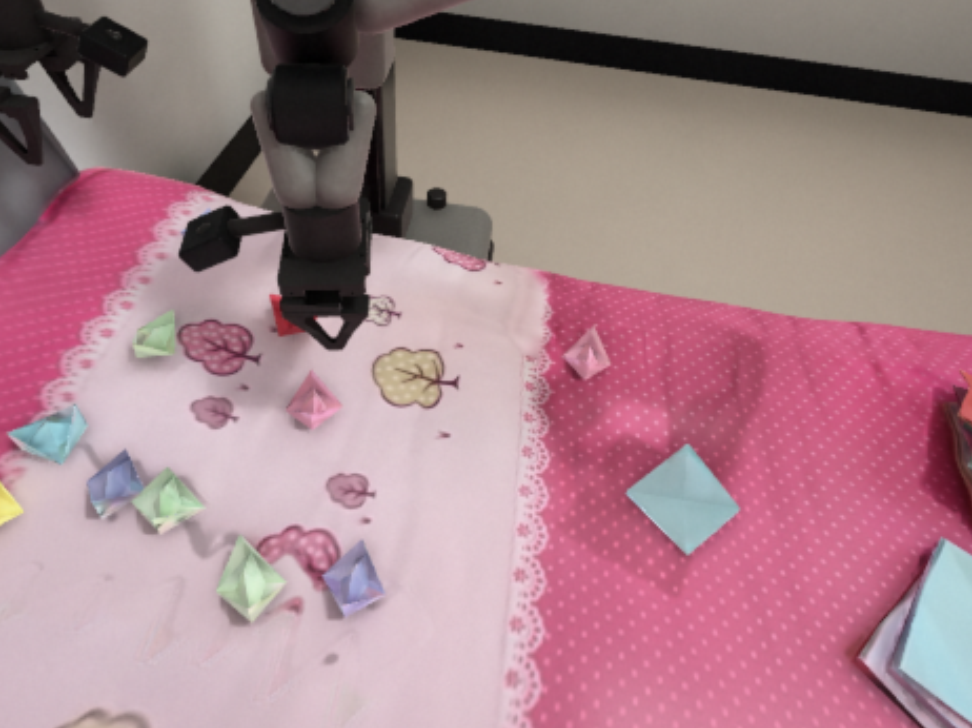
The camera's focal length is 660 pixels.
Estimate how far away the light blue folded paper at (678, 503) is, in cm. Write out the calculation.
True size ≈ 7.0 cm
Endpoints: (656, 523), (713, 475)
Size in pixels = √((713 − 656)² + (523 − 475)²) = 75 px
Depth = focal length × true size ÷ size in pixels = 660 × 7.0 ÷ 75 = 61.6 cm
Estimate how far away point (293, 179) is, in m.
0.460
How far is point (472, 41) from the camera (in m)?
2.272
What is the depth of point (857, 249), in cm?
163.9
